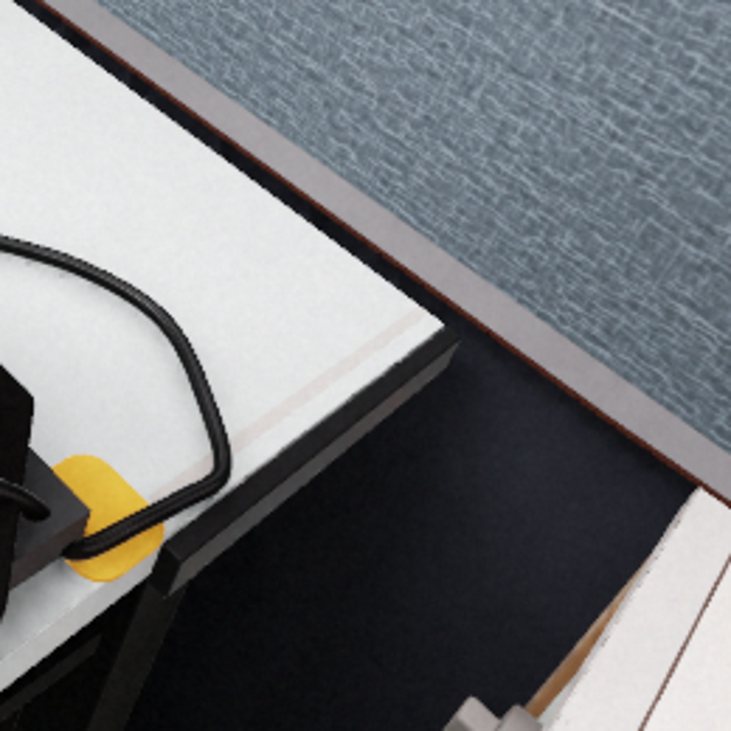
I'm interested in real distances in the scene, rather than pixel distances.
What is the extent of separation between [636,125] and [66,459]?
216 mm

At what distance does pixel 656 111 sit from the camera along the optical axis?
34.9 cm

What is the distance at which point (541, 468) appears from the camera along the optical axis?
434 millimetres

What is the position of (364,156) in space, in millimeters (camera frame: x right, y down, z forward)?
(-1, -86, 419)

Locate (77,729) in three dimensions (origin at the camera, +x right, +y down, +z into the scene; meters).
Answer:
(-0.136, 0.167, 0.509)

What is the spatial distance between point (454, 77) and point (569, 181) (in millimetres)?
57

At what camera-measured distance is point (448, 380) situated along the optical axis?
441 millimetres

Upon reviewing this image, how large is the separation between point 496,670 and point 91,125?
29.5 centimetres

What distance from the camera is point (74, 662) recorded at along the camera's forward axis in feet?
1.514

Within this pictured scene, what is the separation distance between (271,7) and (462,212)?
117 mm

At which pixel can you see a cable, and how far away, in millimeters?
(223, 470), 298 millimeters

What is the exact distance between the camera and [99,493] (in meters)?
0.283

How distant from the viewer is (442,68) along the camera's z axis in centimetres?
38.4

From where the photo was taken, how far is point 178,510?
285 millimetres

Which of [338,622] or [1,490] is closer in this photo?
[1,490]

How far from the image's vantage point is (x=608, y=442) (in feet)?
1.351
